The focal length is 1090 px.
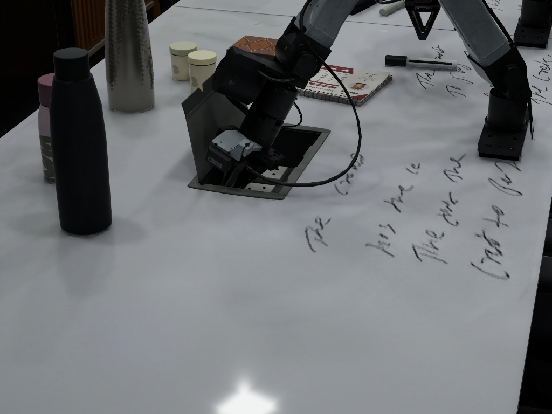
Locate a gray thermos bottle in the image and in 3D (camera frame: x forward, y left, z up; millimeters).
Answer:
(137,85), at (1892, 241, 210)

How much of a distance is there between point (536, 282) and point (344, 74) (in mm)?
766

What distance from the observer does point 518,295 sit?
53.97 inches

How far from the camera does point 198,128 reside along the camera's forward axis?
1658 mm

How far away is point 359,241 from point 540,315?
0.480 m

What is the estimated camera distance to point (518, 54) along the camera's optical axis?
5.628ft

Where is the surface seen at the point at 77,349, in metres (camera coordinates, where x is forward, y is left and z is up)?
(1.268, 0.231, -0.165)

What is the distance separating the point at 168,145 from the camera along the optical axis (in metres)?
1.791

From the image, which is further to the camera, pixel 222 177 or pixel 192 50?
pixel 192 50

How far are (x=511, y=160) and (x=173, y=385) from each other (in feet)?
2.521

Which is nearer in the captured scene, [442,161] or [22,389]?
[22,389]

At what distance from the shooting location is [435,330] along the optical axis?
4.267ft

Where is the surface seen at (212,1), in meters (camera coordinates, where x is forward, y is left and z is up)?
(2.522, 0.147, 0.475)

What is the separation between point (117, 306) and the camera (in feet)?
4.430

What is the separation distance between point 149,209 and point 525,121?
64.7 centimetres

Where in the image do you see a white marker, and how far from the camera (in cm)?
[402, 61], 211.4 cm

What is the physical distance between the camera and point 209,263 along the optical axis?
1444 millimetres

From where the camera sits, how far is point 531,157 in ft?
5.727

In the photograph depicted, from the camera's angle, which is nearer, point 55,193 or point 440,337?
point 440,337

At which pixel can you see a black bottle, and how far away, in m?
[85, 214], 1.495 m
